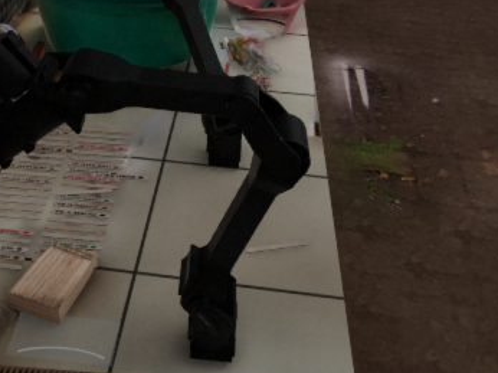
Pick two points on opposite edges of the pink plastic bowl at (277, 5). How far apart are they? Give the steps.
Actual span ≈ 18.8 cm
Edge pixels: (227, 7), (299, 7)
Span in the image = 299 − 227 = 72 px
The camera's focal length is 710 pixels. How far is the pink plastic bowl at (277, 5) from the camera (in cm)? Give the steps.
Depth = focal length × actual span ÷ span in the image = 710 × 18.8 ÷ 72 = 185.4 cm
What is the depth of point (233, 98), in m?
0.798
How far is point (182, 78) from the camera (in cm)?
81.9
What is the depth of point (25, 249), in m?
1.212
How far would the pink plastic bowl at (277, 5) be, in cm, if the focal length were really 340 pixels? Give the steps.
Depth = focal length × actual span ÷ span in the image = 340 × 18.8 ÷ 72 = 88.8 cm
